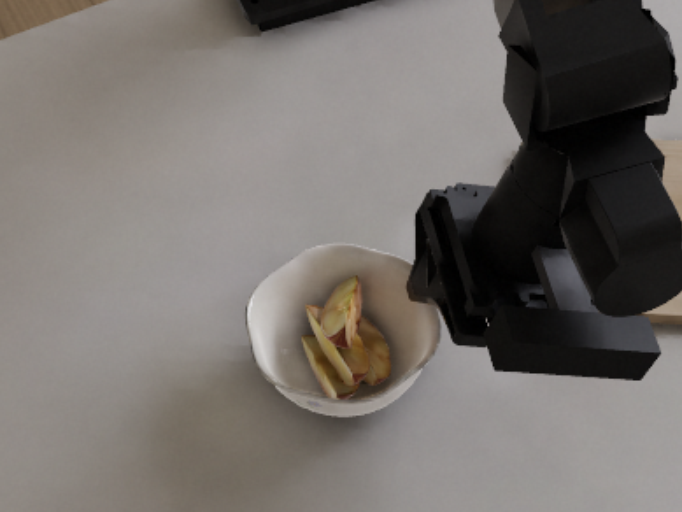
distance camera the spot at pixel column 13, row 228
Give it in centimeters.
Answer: around 137 cm
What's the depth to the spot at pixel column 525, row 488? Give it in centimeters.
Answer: around 122 cm
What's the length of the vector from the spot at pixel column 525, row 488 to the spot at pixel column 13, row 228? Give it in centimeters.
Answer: around 40 cm
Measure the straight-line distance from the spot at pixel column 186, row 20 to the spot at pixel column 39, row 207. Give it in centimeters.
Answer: around 20 cm
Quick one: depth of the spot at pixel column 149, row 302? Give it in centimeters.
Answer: around 132 cm
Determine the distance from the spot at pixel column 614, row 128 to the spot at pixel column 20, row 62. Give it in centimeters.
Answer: around 58 cm
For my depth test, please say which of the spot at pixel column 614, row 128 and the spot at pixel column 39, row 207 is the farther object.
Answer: the spot at pixel column 39, row 207
